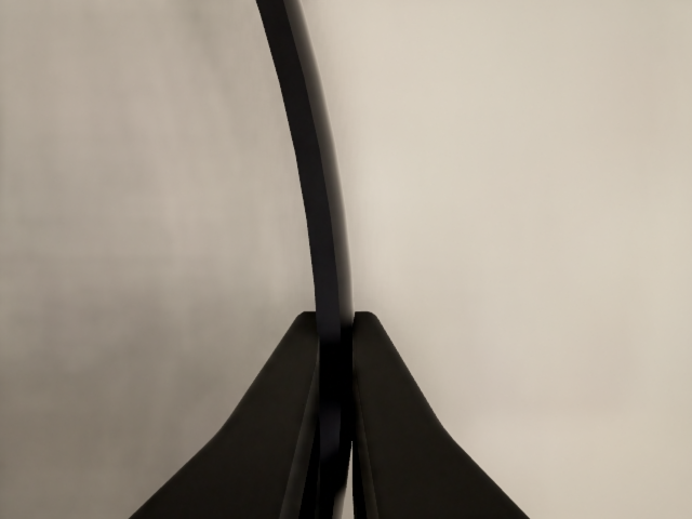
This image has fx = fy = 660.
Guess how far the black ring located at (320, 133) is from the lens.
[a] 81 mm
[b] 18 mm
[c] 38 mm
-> [a]
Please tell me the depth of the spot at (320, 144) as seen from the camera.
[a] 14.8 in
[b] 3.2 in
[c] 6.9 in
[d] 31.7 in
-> [b]
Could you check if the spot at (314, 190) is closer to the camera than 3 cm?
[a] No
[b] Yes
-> [a]
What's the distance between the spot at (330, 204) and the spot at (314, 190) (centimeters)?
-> 0.3 cm
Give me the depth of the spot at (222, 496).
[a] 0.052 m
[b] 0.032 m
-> [a]
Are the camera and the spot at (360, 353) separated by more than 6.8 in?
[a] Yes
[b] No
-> [b]
